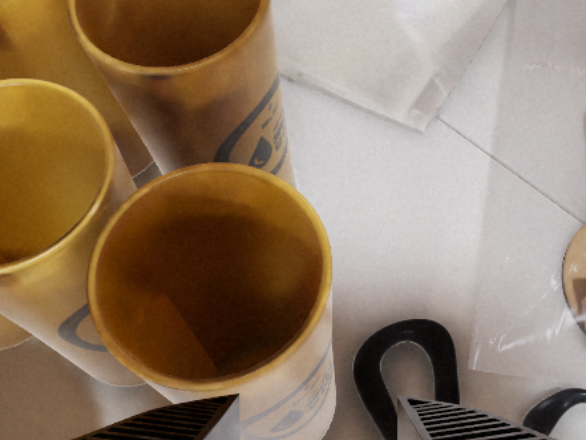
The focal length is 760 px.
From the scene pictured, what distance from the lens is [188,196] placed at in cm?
22.8

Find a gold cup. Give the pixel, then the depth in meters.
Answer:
[242, 305], 0.297 meters

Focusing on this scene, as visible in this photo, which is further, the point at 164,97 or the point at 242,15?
the point at 242,15

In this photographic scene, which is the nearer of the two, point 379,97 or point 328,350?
point 328,350

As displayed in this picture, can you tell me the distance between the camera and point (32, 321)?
0.246 metres

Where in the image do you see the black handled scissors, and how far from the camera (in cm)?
(379, 400), 31.0 cm

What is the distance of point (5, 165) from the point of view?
0.265 m

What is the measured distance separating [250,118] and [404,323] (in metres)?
0.114

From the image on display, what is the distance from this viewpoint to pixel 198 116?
0.259m

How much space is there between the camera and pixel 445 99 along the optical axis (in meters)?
0.386

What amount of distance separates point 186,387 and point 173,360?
81 millimetres

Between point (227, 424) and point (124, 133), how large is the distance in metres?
0.231

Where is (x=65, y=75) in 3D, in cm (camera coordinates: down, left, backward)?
(-5.5, 8.7, -29.7)

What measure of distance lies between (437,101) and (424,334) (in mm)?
127

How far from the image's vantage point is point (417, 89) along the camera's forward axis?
0.388 m

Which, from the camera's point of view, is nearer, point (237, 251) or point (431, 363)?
point (237, 251)

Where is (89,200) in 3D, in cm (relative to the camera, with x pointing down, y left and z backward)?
(-0.8, 7.7, -29.4)

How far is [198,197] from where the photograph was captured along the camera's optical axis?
0.230 meters

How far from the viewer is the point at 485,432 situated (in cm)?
12.2
